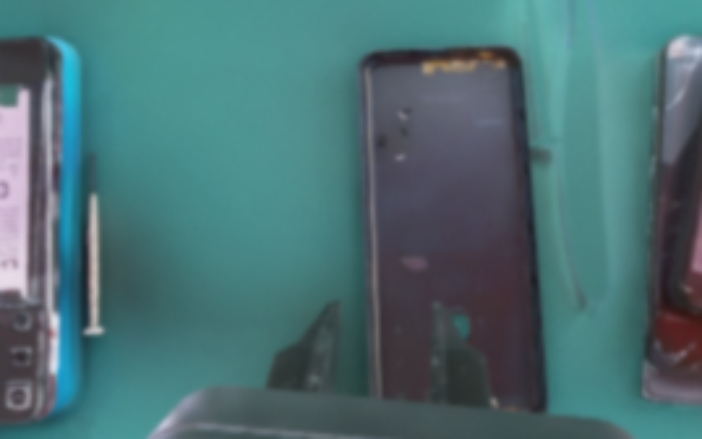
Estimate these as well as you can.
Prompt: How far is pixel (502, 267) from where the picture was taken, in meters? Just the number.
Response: 0.247

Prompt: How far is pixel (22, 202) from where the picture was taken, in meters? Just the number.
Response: 0.256

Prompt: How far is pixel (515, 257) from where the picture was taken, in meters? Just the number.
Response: 0.247

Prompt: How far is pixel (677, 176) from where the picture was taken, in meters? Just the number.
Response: 0.228

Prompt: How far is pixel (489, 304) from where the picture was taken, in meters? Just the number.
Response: 0.247

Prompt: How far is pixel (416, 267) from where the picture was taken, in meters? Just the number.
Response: 0.252

